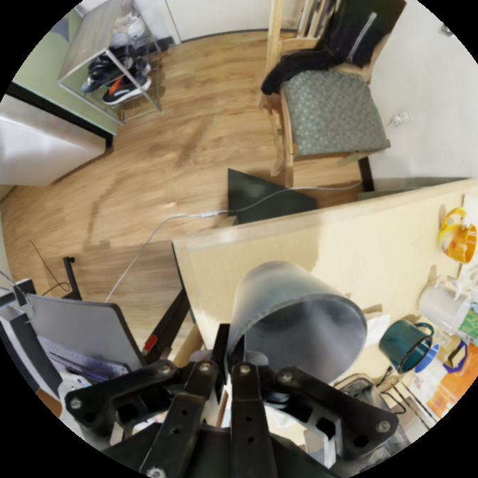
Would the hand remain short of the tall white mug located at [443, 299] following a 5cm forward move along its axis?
yes
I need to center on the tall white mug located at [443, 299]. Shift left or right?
right
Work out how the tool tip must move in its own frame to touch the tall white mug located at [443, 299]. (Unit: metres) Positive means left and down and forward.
[-0.413, 0.094, 0.104]
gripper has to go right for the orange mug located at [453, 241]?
yes
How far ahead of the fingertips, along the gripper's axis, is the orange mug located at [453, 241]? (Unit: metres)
0.118
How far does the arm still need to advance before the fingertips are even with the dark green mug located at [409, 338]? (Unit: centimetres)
10.8
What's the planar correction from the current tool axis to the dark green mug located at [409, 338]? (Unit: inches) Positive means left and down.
[-12.9, 6.5]
